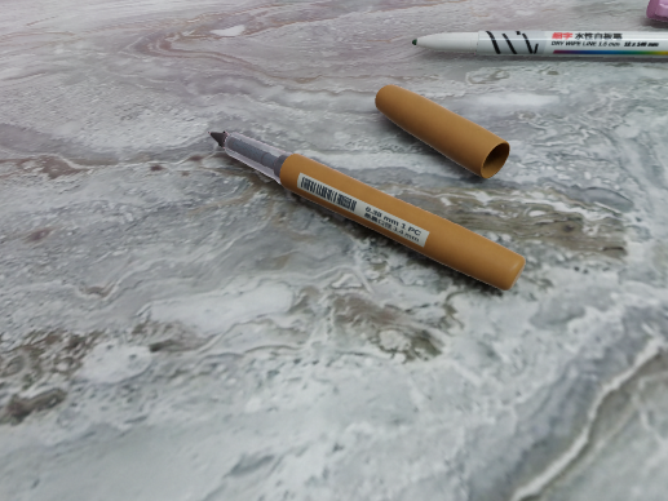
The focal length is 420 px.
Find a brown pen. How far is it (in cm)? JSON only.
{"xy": [508, 267], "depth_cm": 10.3}
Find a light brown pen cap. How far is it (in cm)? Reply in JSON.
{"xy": [480, 153], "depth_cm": 13.5}
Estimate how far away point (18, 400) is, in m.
0.10
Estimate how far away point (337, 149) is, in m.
0.16
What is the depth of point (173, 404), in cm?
9.5
